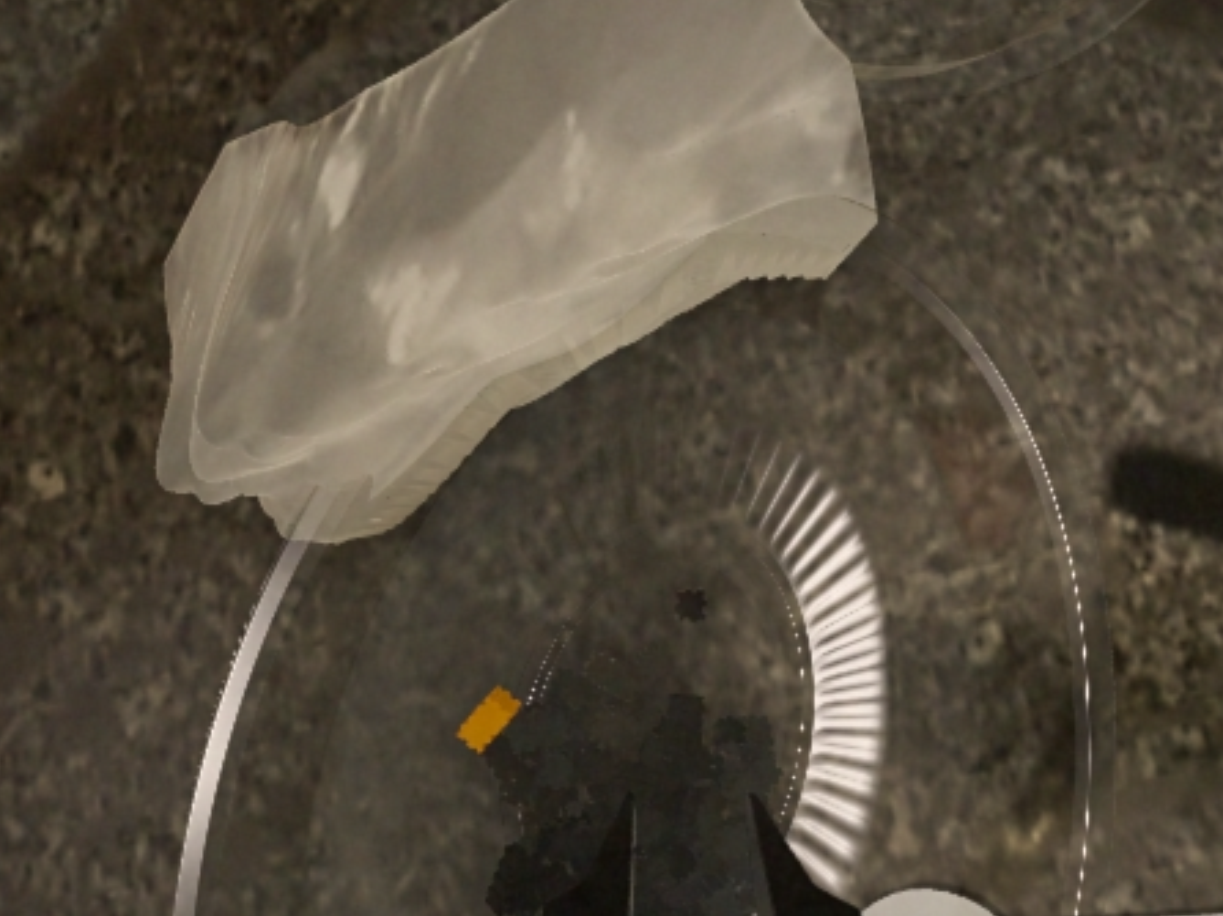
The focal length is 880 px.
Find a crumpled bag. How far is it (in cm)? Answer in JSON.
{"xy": [706, 108], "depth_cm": 15.1}
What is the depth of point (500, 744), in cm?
21.0
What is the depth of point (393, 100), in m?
0.174
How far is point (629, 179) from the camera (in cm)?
15.3
